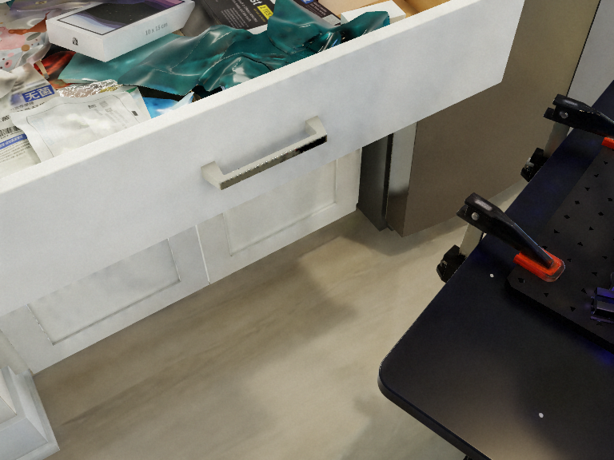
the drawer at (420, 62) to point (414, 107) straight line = 7.0 centimeters
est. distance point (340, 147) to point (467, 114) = 56.4 centimeters
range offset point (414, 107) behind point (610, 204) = 16.7 centimeters
